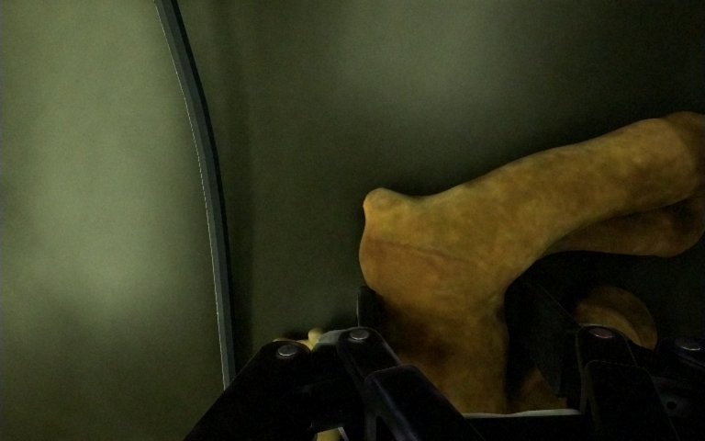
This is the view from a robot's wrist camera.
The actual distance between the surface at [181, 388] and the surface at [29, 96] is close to 5.2 inches.
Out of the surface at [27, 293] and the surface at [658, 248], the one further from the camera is the surface at [27, 293].
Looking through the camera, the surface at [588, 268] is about 7.5 inches away.
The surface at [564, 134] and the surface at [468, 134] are 1.4 inches apart.
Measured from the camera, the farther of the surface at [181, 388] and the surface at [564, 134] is the surface at [181, 388].
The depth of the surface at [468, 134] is 6.9 inches.
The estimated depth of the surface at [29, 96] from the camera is 6.8 inches.
